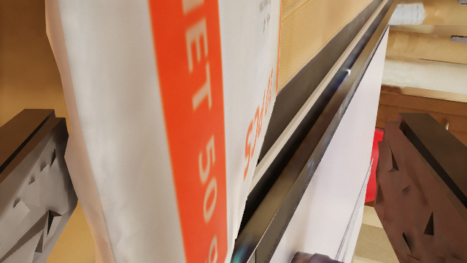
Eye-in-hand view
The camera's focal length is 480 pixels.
delta to the long straightedge ruler near (252, 229) (gripper frame) (centimetres; positive means right and down and forward) = [1, 12, 14]
